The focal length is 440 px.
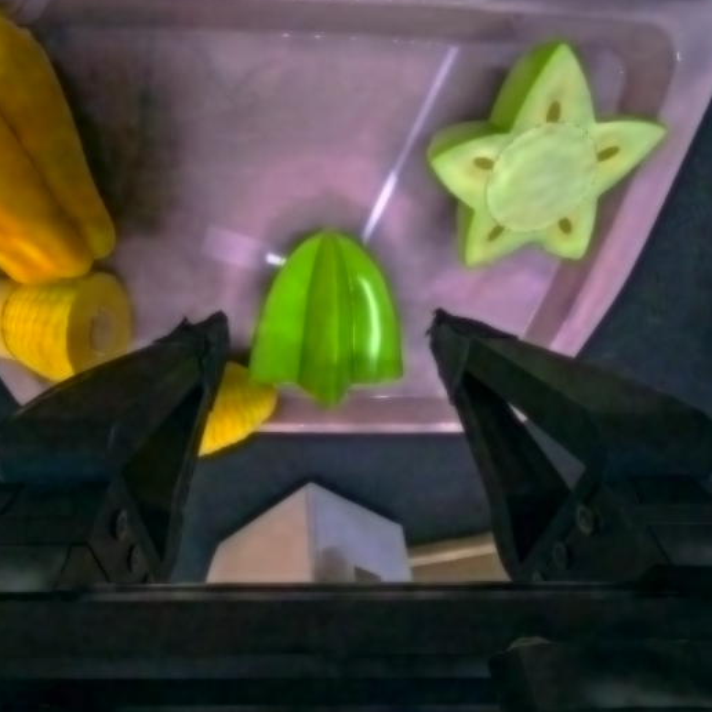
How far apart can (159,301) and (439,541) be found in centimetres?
22.7

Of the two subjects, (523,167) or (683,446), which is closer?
(683,446)

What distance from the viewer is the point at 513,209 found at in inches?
4.58

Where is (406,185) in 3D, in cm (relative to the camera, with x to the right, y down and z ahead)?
(1.4, -5.1, 14.0)

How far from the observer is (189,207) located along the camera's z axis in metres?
0.135

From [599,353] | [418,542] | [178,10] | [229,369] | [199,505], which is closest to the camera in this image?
[178,10]

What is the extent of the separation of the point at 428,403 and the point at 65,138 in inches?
6.21

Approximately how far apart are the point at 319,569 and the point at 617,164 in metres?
0.179

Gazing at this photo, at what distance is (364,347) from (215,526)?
7.12 inches

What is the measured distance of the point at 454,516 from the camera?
0.272 meters

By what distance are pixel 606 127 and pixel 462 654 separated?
0.359 feet

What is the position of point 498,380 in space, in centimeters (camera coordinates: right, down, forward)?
(3.3, 0.6, 11.0)

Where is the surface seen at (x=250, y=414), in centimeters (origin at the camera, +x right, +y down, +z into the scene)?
(-3.9, 2.2, 15.9)

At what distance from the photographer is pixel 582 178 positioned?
11.3 cm

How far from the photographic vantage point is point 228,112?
0.395ft

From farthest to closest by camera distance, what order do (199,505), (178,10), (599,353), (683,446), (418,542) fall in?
1. (418,542)
2. (199,505)
3. (599,353)
4. (178,10)
5. (683,446)

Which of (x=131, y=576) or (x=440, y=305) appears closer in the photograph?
(x=131, y=576)

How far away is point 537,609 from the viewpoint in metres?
0.062

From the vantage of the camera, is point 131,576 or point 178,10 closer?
point 131,576

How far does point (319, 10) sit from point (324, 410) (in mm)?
134

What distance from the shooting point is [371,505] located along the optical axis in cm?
25.7

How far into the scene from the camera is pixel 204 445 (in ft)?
0.502

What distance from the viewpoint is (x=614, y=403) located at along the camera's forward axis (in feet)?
0.271
